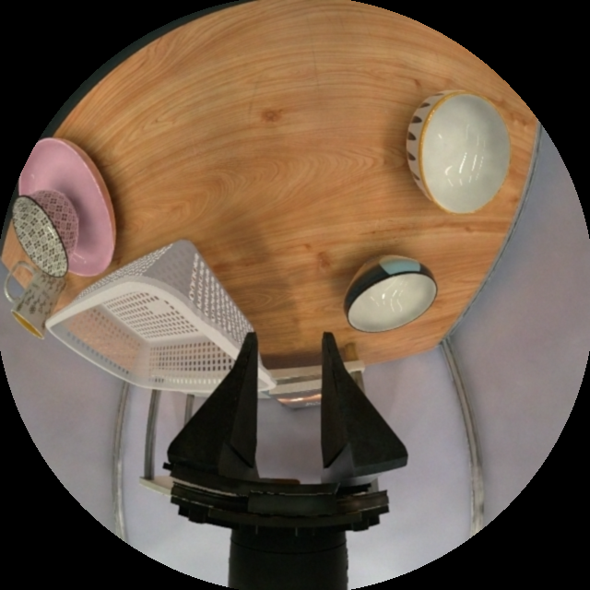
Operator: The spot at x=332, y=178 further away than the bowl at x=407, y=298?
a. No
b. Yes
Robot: a. No
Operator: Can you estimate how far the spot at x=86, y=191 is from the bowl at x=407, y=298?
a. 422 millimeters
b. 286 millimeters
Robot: a. 422 millimeters
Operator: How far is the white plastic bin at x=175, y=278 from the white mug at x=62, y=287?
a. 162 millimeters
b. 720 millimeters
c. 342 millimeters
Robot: c. 342 millimeters
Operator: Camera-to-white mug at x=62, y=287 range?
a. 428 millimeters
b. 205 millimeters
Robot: b. 205 millimeters
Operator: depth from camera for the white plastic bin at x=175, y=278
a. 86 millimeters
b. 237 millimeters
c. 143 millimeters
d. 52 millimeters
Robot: c. 143 millimeters
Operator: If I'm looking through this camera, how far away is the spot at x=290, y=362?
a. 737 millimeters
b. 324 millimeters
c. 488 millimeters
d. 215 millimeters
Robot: c. 488 millimeters
